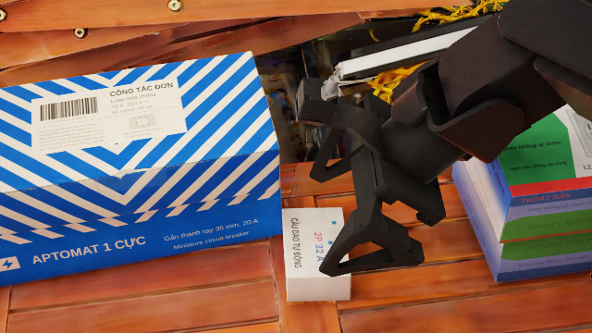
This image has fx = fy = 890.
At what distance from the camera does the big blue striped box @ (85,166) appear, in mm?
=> That's 683 millimeters.
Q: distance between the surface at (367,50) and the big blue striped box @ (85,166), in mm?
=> About 522 millimeters.
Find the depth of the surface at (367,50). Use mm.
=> It's about 1117 millimeters away.
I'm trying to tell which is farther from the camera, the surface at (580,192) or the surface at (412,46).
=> The surface at (412,46) is the more distant one.
